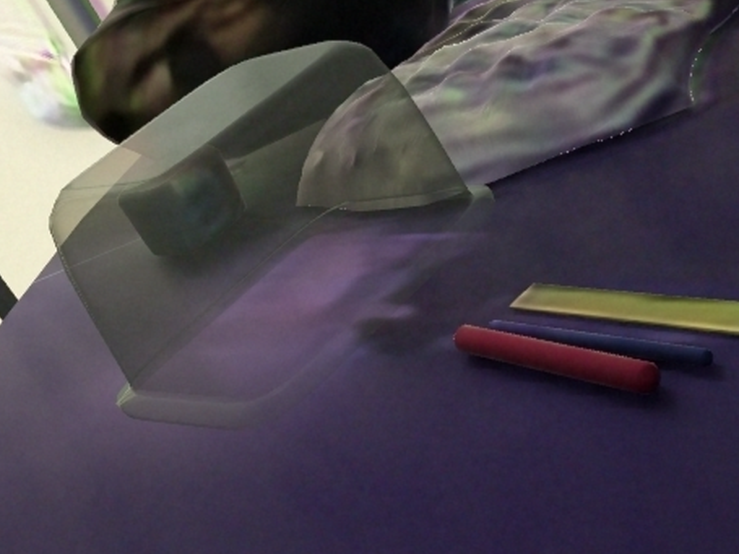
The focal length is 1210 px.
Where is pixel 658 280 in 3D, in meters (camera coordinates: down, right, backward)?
(0.001, 0.138, -0.565)

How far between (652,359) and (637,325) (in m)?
0.033

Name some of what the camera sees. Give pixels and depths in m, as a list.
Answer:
- flat yellow stick [605, 302]: 0.565 m
- clear plastic container [302, 150]: 0.655 m

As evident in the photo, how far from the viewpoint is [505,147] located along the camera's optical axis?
0.756m

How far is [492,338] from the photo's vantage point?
1.856ft

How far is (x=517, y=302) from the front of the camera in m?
0.609

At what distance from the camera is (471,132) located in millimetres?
768

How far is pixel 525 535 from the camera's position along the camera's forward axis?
0.451 metres

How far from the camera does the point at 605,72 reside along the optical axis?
29.21 inches

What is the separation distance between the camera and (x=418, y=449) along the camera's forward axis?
0.542 meters

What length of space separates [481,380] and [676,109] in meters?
0.254

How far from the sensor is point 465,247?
27.86 inches

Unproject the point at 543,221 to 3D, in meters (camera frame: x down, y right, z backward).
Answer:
(-0.032, 0.100, -0.686)
